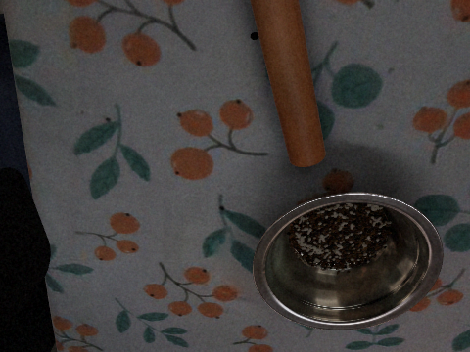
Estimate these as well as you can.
Input: More than 0.06 metres wide: is that true of the steel bowl? True or false?
Output: True
Input: Could you work out the distance between the steel bowl @ 328,301 and the rolling pin @ 302,125 in m? Round it.
Output: 0.16 metres
